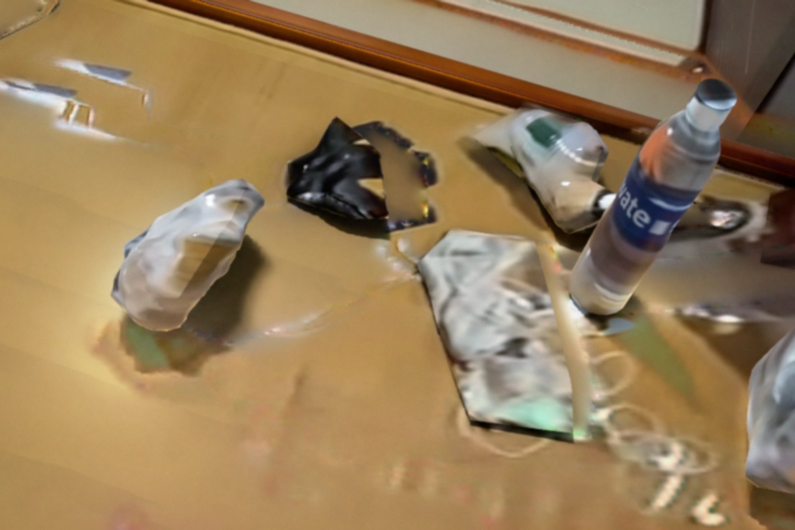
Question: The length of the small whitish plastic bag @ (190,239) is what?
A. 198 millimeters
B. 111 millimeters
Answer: A.

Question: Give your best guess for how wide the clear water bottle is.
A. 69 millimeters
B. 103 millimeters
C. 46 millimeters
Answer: A.

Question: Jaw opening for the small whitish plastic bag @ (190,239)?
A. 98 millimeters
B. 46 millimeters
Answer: A.

